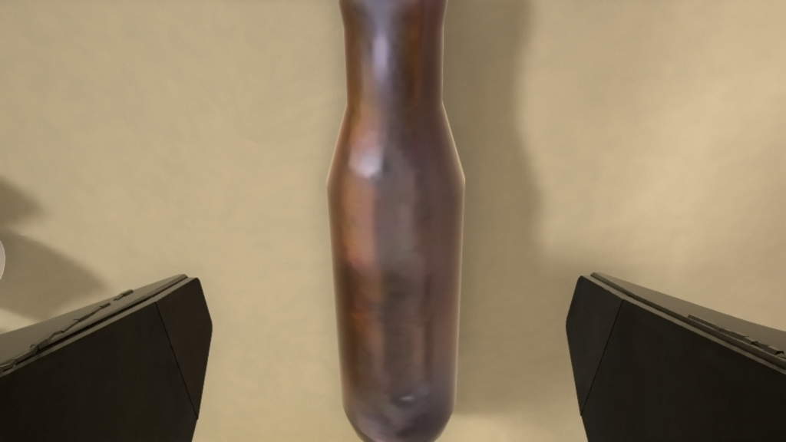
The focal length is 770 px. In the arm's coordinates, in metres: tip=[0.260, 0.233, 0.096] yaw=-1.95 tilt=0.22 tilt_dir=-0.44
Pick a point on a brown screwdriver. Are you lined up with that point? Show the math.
Brown screwdriver: at (399, 177)
Where the gripper would land: (386, 232)
Error right in the picture ~ 0.001 m
Error up in the picture ~ 0.008 m
Picture right, in the arm's axes = (cos(yaw), sin(yaw)) = (cos(-1.95), sin(-1.95)) = (-0.370, -0.929)
Picture up, in the arm's axes = (-sin(yaw), cos(yaw)) = (0.929, -0.370)
Move = error right * picture right + error up * picture up = 0.001 * (-0.370, -0.929) + 0.008 * (0.929, -0.370) = (0.007, -0.004) m
New position = tip + move = (0.260, 0.233) + (0.007, -0.004) = (0.267, 0.229) m
Distance to move = sqrt(0.007**2 + (-0.004)**2) = 0.008 m
Lined up (within 0.02 m)? 0.008 < 0.02, so yes
